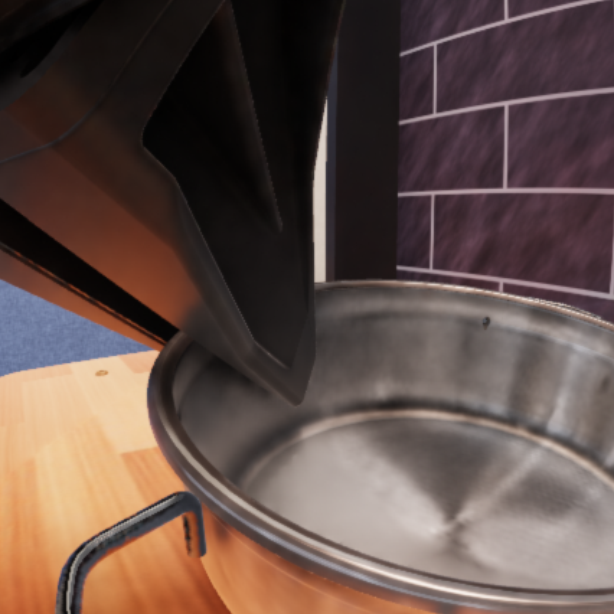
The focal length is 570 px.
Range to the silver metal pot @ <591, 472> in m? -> 0.108
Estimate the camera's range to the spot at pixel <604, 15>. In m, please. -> 0.212
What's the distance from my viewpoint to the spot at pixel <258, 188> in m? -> 0.085
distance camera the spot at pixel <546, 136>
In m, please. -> 0.249
